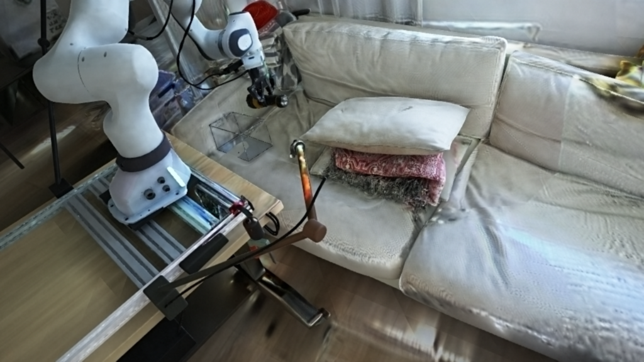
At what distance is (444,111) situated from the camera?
1.35 meters

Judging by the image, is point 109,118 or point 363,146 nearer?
point 109,118

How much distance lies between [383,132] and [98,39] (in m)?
0.87

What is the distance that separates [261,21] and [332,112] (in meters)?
0.60

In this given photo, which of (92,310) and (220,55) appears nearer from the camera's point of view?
(92,310)

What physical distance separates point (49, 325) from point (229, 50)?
3.006ft

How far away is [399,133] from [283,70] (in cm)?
80.5

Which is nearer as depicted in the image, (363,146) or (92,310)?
(92,310)

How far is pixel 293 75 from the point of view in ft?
6.13

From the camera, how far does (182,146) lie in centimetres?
121.9

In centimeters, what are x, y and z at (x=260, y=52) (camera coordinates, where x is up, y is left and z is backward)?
(46.4, 22.1, -137.9)

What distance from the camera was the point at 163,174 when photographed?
3.145ft

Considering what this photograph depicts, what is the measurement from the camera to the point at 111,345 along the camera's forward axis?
77.5cm

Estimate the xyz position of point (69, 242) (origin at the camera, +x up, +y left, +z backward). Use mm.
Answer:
(-159, 657, -994)

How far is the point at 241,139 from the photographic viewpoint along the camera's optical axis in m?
1.54

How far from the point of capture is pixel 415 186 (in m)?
1.29

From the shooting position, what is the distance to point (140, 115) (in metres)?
0.86

